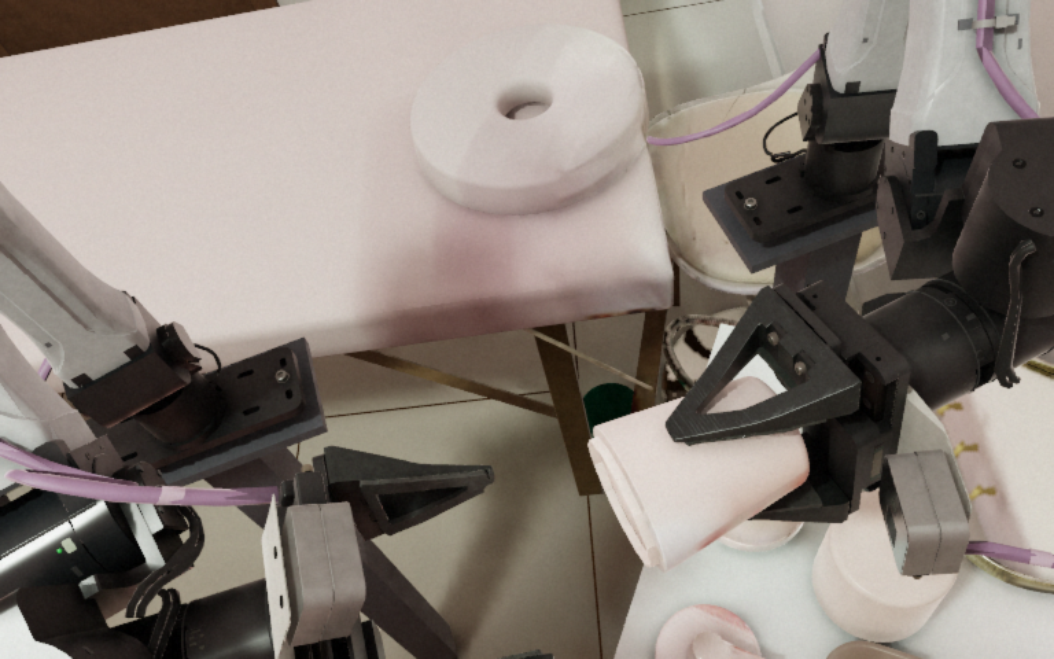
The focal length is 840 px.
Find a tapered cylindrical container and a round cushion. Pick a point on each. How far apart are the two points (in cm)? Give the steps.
Tapered cylindrical container: at (688, 490), depth ≈ 37.2 cm
Round cushion: at (597, 89), depth ≈ 104.3 cm
Gap in the image plane ≈ 37.1 cm
Depth gap = 104.3 - 37.2 = 67.1 cm
Distance = √(gap in the image plane² + depth gap²) = √(37.1² + 67.1²) = 76.7 cm
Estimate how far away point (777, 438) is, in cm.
38.2
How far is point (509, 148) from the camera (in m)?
1.01
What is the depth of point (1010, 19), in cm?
40.2
